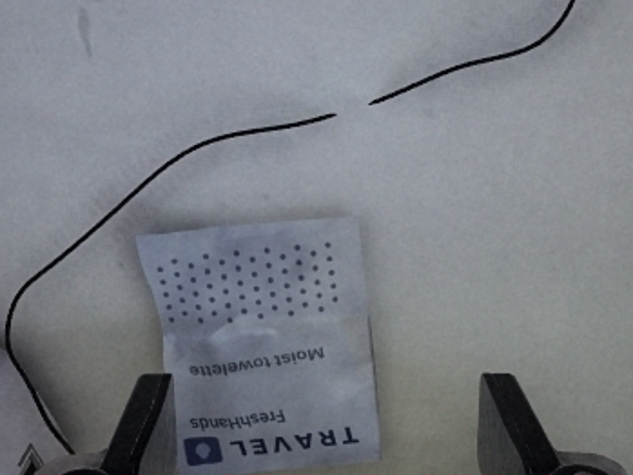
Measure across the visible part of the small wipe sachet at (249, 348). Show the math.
Real size ≈ 5.9 cm
Edge pixels: (163, 359), (371, 334)
Size in the image = √((371 − 163)² + (359 − 334)²) = 209 px
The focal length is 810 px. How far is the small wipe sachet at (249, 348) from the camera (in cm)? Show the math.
Distance = focal length × real size / size in the image = 810 × 5.9 / 209 = 22.9 cm
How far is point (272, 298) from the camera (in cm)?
22.3
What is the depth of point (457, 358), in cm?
23.3
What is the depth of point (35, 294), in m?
0.227
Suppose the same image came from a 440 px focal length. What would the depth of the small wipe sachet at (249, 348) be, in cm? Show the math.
Distance = focal length × real size / size in the image = 440 × 5.9 / 209 = 12.4 cm
